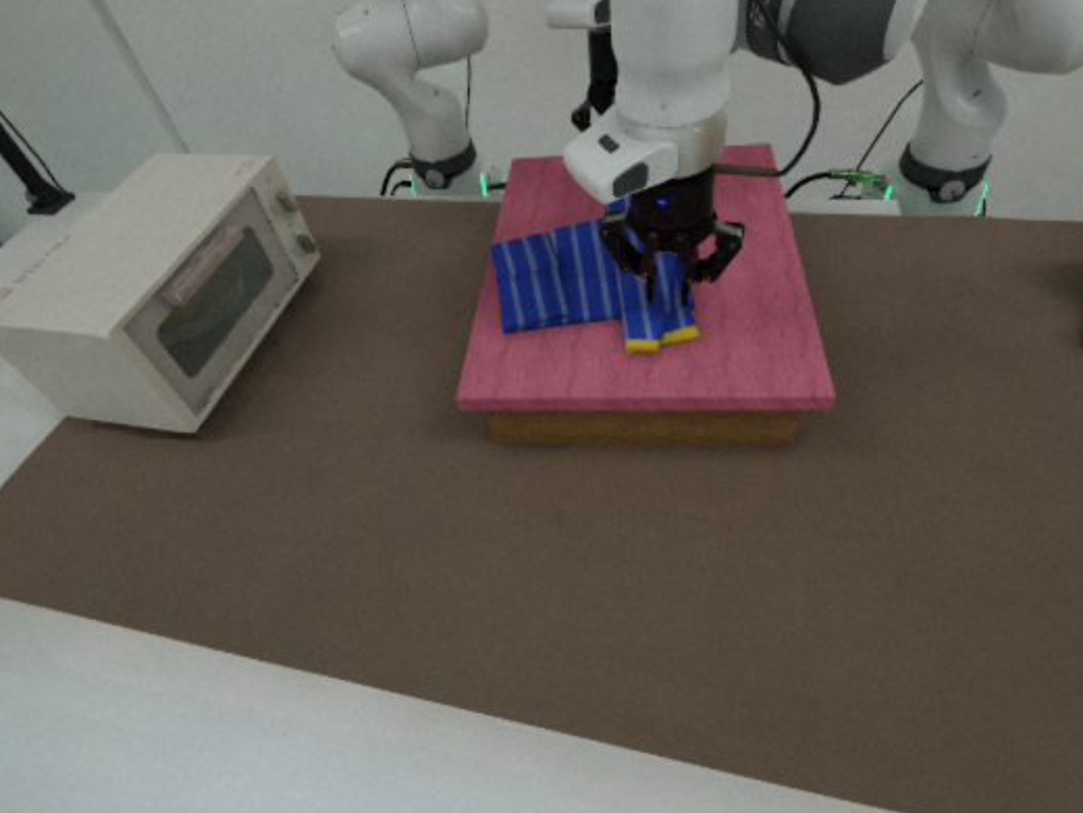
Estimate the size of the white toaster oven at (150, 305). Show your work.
True size ~ 41.6 cm
Endpoints: (54, 403), (282, 174)
Size in pixels = sqrt((282 - 54)**2 + (403 - 174)**2) = 323 px
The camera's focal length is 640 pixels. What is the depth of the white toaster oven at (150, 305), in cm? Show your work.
Distance = focal length * true size / size in pixels = 640 * 41.6 / 323 = 82.4 cm
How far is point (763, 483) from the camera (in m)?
0.698
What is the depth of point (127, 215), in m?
0.830
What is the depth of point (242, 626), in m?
0.656
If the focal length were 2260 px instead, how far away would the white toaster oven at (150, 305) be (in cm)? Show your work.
Distance = focal length * true size / size in pixels = 2260 * 41.6 / 323 = 291.1 cm
